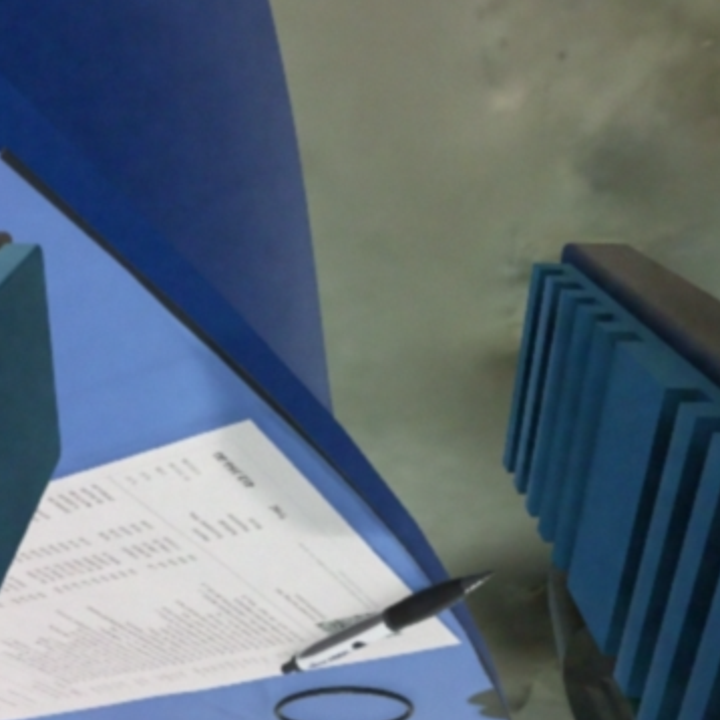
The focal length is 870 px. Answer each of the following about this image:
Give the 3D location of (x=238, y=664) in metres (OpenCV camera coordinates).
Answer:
(-0.060, 0.150, 0.413)

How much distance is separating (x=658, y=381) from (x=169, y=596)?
1.063 feet

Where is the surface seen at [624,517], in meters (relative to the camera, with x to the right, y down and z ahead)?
(0.017, 0.010, 0.058)

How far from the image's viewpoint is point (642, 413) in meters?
0.06

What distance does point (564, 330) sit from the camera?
71mm

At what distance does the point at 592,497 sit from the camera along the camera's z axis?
2.50 inches

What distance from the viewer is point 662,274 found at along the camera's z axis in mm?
72

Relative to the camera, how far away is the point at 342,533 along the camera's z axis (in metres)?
0.31

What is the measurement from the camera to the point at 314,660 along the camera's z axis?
0.38m

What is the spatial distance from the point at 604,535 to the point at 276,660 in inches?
14.89

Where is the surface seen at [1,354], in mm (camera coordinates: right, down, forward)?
(-27, 0, 63)

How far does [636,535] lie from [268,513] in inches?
9.79

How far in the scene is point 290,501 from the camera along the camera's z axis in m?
0.29

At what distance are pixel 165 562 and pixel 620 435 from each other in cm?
28.9

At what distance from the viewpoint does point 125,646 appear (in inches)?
15.27

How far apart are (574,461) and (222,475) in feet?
0.72

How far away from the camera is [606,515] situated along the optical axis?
0.06 m

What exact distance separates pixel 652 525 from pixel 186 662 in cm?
39.3
